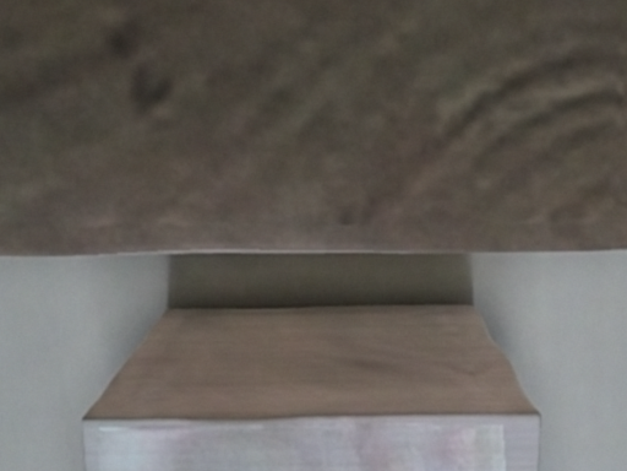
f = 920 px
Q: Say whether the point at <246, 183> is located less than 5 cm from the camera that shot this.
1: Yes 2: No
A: 2
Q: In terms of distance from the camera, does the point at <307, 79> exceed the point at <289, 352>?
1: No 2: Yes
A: 1
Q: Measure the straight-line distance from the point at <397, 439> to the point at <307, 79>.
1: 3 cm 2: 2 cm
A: 1
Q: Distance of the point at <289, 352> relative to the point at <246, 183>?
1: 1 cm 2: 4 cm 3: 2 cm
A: 2
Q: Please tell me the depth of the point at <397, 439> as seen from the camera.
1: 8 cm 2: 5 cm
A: 1
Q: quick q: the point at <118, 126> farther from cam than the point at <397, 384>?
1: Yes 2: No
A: 2
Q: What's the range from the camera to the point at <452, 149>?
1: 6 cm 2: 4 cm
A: 1
